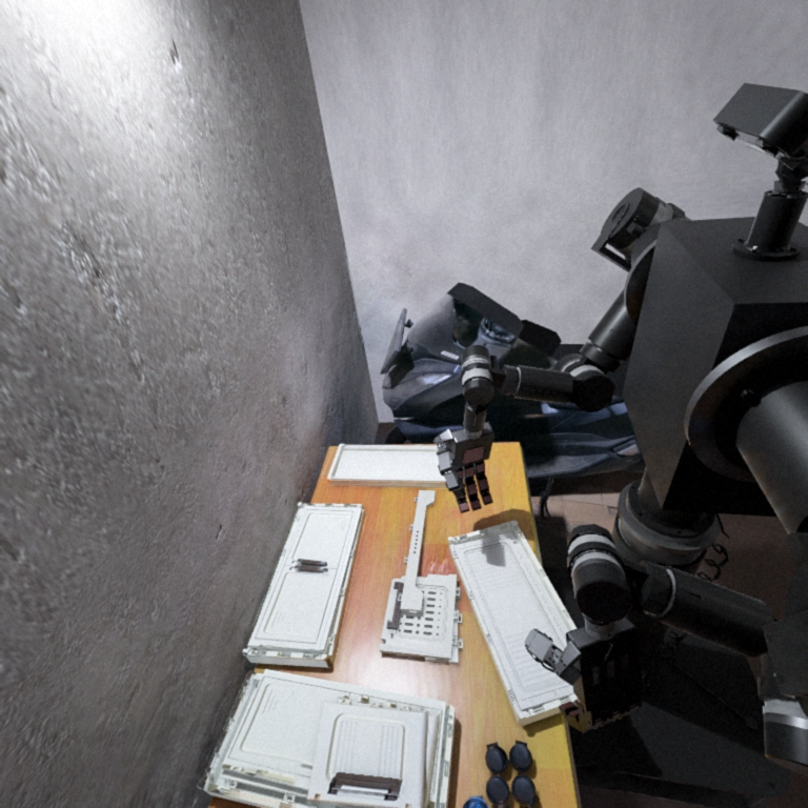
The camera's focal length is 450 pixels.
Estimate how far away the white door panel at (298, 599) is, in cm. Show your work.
Physical span: about 43.7 cm
Edge pixels: (285, 650), (324, 506)
Apparent span = sqrt((324 - 285)^2 + (650 - 506)^2) = 149 px
Distance = focal length * physical span / apparent span = 450 * 43.7 / 149 = 132.0 cm
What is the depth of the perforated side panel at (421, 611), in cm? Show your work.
Physical span: about 20.3 cm
Edge pixels: (416, 656), (425, 577)
Apparent span = sqrt((425 - 416)^2 + (656 - 577)^2) = 80 px
Distance = focal length * physical span / apparent span = 450 * 20.3 / 80 = 114.2 cm
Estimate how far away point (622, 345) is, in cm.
104.0
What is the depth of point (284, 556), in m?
1.322
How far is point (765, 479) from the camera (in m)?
0.451
